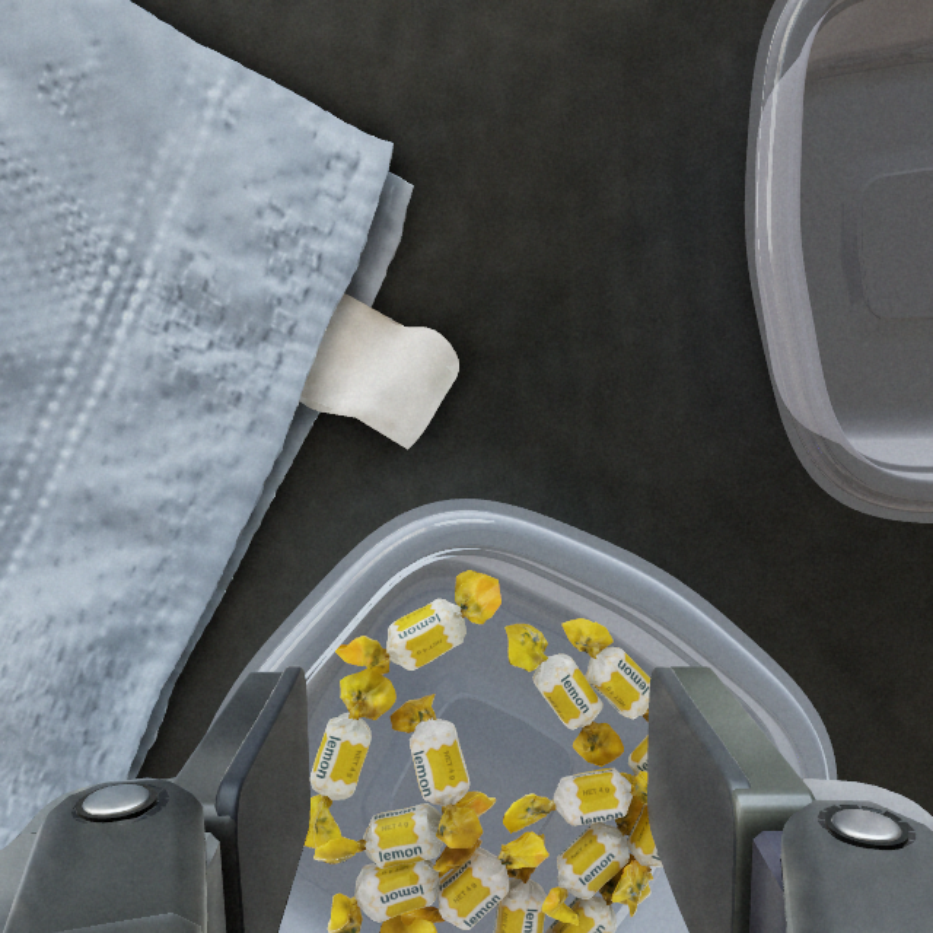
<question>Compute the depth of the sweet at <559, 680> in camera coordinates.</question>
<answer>From the lens, the sweet at <559, 680> is about 11.8in away.</answer>
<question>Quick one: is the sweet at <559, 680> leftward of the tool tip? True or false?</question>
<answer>False.</answer>
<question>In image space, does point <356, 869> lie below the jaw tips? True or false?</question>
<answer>True.</answer>
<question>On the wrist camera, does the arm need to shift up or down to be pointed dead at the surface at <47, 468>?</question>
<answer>To line up on the surface at <47, 468>, the camera view shows the gripper should go up.</answer>
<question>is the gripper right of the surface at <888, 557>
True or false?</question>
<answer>False.</answer>
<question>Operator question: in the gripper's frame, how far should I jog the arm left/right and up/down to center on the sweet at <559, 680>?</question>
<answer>Aligning the claw with the sweet at <559, 680> in gripper coordinates takes 1.1in right and 2.1in down.</answer>
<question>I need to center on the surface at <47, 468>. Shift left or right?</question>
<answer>Measured against the claw, the surface at <47, 468> lies left.</answer>
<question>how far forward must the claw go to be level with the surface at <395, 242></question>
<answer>Along the gripper's pointing direction, the surface at <395, 242> lies ahead of the fingertips by 7.4in.</answer>
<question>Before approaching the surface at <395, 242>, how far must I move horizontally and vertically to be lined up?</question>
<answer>In the wrist camera view, aligning the jaws with the surface at <395, 242> takes a move of 1.0in left and 3.4in up.</answer>
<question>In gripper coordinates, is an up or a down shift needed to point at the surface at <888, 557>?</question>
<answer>In the tool frame, the vertical direction toward the surface at <888, 557> is down.</answer>
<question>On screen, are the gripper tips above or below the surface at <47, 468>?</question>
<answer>In the picture, the gripper tips are below the surface at <47, 468>.</answer>
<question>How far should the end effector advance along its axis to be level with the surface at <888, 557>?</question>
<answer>Depth-wise, along the approach, the surface at <888, 557> lies in front of the fingers by 8.4in.</answer>
